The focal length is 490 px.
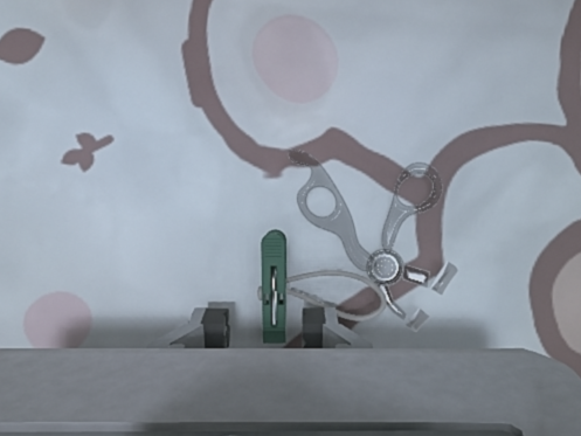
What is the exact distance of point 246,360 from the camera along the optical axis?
155mm

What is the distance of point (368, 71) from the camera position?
0.248 m

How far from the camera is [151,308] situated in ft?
0.774

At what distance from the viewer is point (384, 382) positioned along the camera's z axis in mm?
144

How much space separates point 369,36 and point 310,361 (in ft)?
0.559

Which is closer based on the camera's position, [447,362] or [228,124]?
[447,362]

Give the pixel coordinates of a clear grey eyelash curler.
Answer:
(377,267)

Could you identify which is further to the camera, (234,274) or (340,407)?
(234,274)

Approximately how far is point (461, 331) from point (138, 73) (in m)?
0.203

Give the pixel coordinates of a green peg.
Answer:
(274, 329)

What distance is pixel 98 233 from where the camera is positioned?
0.241 meters

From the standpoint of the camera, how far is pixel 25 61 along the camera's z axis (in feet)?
0.810

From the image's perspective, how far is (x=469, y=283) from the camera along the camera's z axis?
237mm

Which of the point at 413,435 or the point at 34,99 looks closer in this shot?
the point at 413,435

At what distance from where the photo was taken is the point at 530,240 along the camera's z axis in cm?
23.9

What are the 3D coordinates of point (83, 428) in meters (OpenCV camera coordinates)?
(-0.055, 0.056, 0.129)

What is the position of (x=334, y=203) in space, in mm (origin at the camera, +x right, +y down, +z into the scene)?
(22, -7, 239)

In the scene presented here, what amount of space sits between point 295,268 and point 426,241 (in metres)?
0.066

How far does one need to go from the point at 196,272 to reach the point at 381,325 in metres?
0.093
